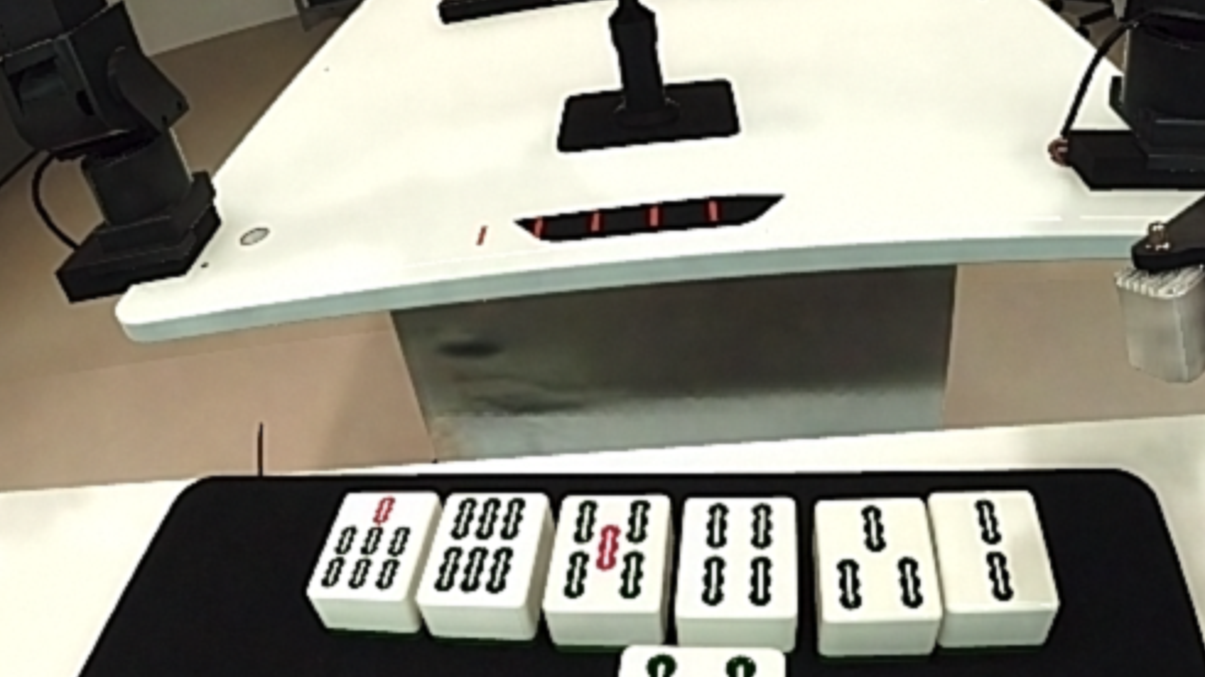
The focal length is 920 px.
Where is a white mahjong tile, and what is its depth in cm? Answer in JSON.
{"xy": [619, 548], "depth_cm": 25.9}
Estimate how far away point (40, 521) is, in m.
0.368
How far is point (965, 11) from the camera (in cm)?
59.8
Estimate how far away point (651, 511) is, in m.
0.266
